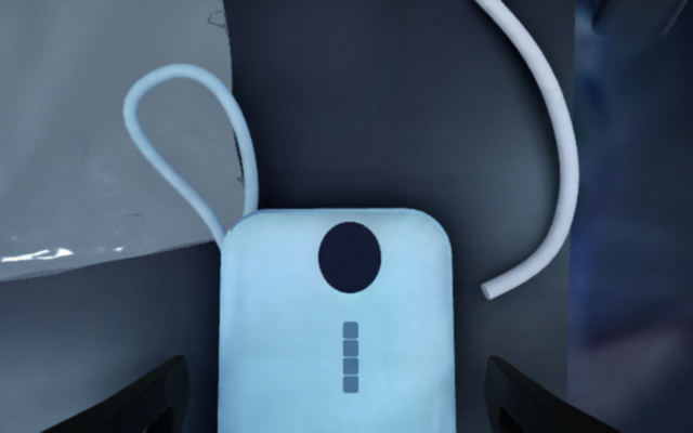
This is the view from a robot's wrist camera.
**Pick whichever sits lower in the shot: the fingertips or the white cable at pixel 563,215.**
The fingertips.

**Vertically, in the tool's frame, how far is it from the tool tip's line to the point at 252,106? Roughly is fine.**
7 cm up.

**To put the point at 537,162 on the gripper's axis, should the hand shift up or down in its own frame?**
Up.

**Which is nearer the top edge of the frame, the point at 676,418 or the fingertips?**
The fingertips.

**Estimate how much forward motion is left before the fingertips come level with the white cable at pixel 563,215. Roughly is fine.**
Approximately 4 cm.

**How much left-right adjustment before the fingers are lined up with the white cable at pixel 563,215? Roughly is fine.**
8 cm right.

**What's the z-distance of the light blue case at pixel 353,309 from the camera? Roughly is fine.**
Approximately 15 cm.

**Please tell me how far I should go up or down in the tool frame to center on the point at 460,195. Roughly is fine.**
4 cm up.

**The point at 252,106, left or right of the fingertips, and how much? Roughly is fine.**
3 cm left.

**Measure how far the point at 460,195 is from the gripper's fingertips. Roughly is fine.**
Approximately 8 cm.

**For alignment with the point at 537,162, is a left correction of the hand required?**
No.

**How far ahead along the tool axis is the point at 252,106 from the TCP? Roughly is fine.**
Approximately 7 cm.

